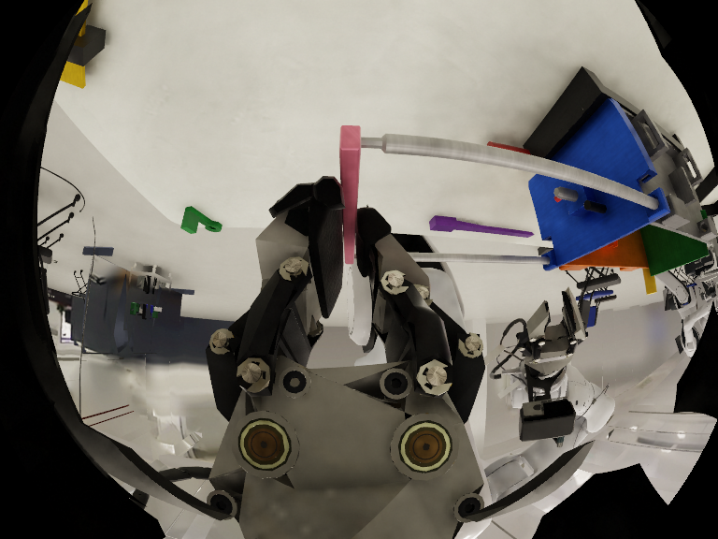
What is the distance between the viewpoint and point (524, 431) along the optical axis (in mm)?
217

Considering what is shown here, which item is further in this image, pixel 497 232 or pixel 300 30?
pixel 497 232

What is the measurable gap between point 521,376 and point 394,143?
414 mm

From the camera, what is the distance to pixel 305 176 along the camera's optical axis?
0.26 metres

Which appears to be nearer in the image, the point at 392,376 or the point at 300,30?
the point at 392,376

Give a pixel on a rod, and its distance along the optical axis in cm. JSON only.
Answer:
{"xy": [399, 142], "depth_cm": 6.8}

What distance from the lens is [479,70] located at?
13.1 centimetres

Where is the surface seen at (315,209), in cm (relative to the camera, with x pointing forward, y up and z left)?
(8.2, 1.9, 1.4)

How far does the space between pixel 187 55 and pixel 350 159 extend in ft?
0.51

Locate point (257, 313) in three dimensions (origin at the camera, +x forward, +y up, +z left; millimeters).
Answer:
(67, -12, 27)

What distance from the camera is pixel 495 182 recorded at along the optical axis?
10.29 inches

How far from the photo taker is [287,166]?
0.24 meters

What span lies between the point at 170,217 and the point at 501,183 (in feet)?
1.48

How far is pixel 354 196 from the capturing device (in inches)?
3.58

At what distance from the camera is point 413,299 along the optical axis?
0.256 ft

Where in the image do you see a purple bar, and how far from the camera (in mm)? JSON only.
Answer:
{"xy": [445, 225], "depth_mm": 345}

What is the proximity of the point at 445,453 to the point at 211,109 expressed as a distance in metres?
0.24

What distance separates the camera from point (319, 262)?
3.51 inches

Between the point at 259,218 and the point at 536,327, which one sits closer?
the point at 536,327
